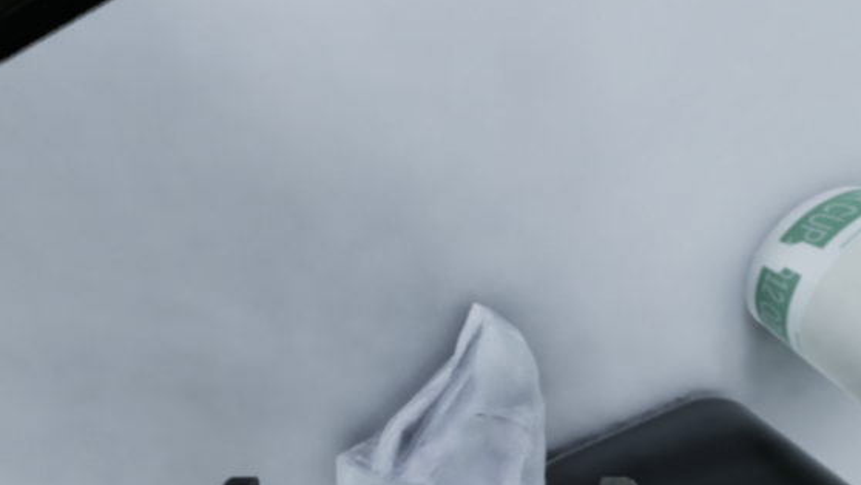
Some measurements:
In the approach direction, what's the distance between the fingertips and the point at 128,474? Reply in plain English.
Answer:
Approx. 23 mm.
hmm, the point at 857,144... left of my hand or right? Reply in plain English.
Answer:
Should be right.
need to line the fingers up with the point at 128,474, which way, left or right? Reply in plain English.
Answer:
My answer: left.
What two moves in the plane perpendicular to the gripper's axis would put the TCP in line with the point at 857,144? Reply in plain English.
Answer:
Aligning the claw with the point at 857,144 in the end effector's frame takes 143 mm to the right and 97 mm up.
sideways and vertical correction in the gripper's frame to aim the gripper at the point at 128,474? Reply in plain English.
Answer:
To line the gripper up with the point at 128,474 in its own frame, it should move 100 mm to the left and 14 mm down.
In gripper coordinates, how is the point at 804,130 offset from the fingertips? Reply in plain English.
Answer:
Move 121 mm to the right, 101 mm up and 24 mm forward.
